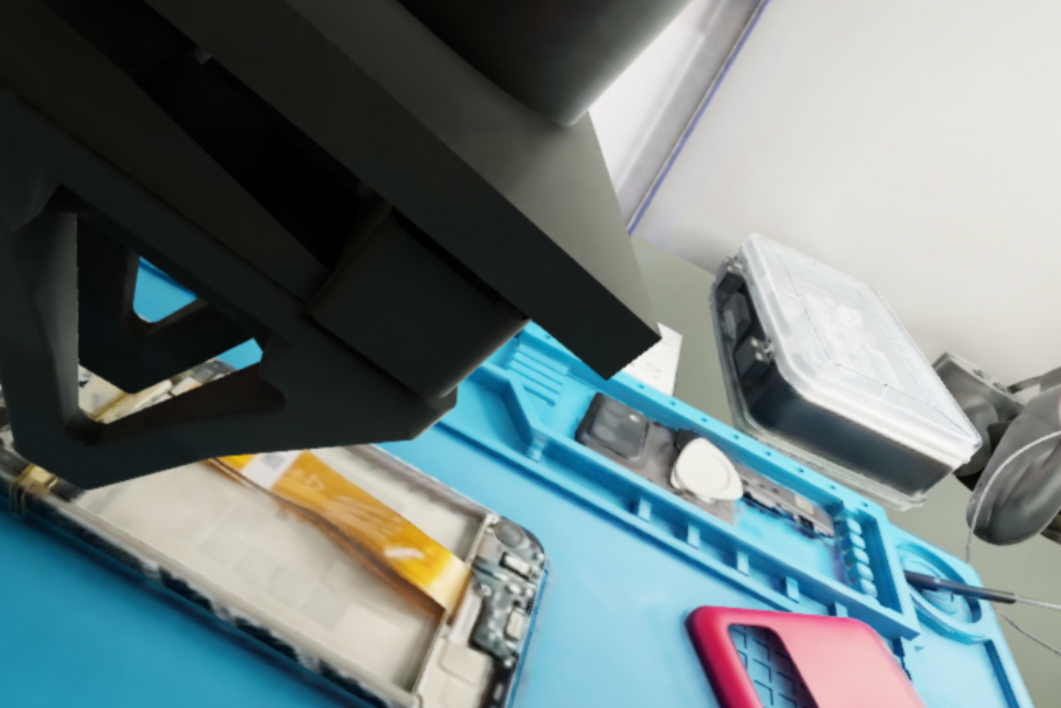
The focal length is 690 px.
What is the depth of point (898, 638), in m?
0.246
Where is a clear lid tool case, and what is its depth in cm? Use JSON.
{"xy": [808, 395], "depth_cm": 29.6}
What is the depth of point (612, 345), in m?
0.056
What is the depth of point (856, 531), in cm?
28.3
